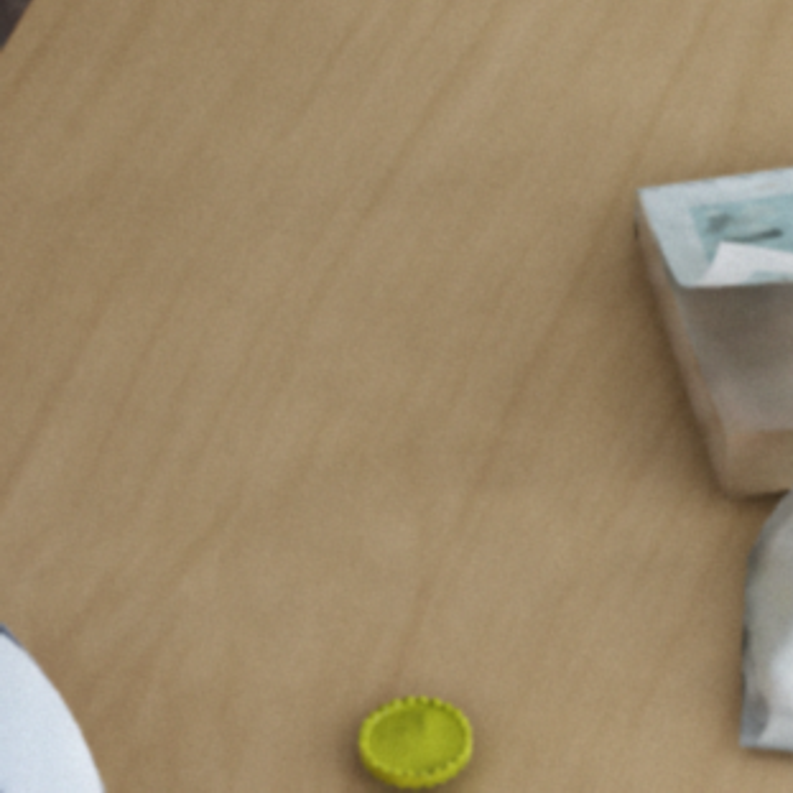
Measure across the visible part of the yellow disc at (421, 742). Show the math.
Real span ~ 3.2 cm
Edges: (360, 742), (471, 742)
Span in pixels = 471 - 360 = 111 px
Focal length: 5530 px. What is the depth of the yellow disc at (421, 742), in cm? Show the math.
Distance = focal length * real span / span in pixels = 5530 * 3.2 / 111 = 159.4 cm
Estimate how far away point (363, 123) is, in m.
1.817
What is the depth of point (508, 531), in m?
1.671
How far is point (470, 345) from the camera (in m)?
1.735
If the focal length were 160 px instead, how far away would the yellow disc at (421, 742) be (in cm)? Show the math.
Distance = focal length * real span / span in pixels = 160 * 3.2 / 111 = 4.6 cm
